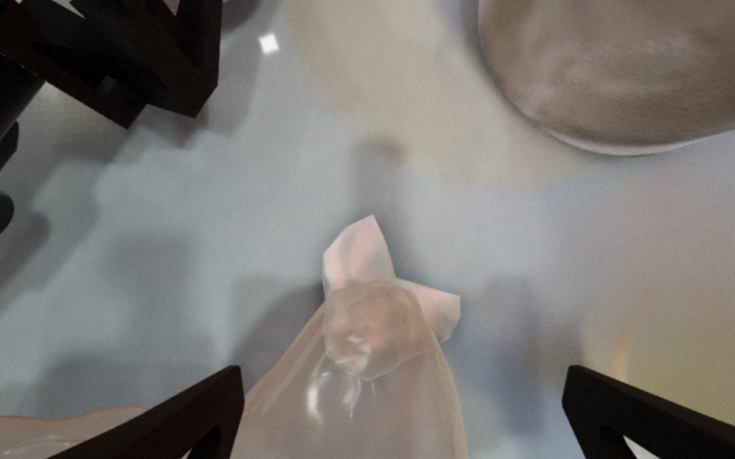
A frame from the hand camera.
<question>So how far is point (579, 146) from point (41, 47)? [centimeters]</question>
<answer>Roughly 23.9 centimeters.</answer>
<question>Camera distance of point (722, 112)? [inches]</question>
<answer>The depth is 4.6 inches.</answer>
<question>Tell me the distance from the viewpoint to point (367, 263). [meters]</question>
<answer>It's about 0.149 meters away.</answer>
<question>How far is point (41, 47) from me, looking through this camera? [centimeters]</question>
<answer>It's about 12.3 centimeters away.</answer>
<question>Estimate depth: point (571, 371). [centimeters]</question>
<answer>Approximately 9.0 centimeters.</answer>
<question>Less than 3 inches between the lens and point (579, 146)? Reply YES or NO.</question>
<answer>NO</answer>
